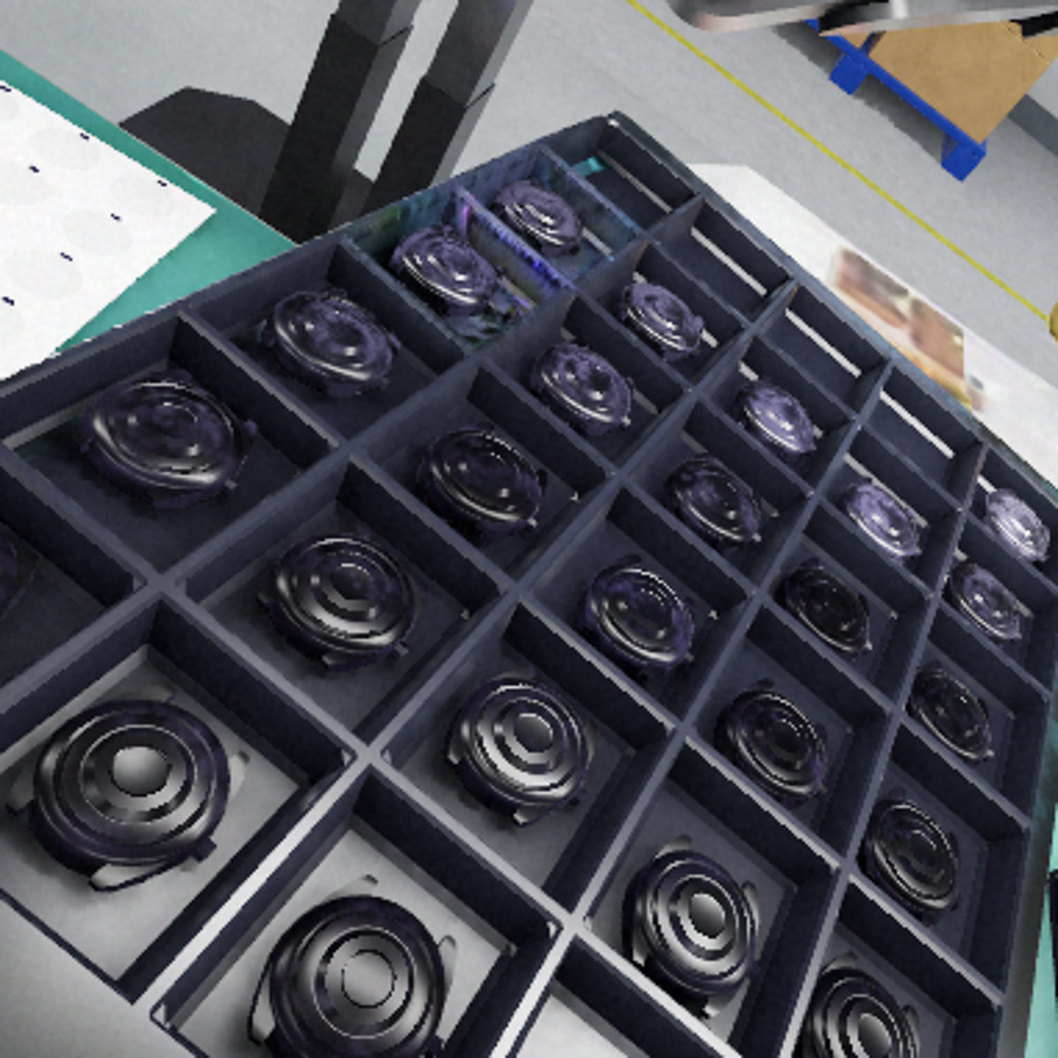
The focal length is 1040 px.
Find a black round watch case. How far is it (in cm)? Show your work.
Pixel: (98, 770)
Edges: (61, 724), (205, 857)
Span in pixels = √((205 - 61)² + (857 - 724)²) = 196 px
Real span ≈ 4.2 cm
Distance from the camera = focal length · real span / span in pixels = 1040 · 4.2 / 196 = 22.3 cm
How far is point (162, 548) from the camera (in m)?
0.269
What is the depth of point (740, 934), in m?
0.280
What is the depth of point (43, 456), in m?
0.267
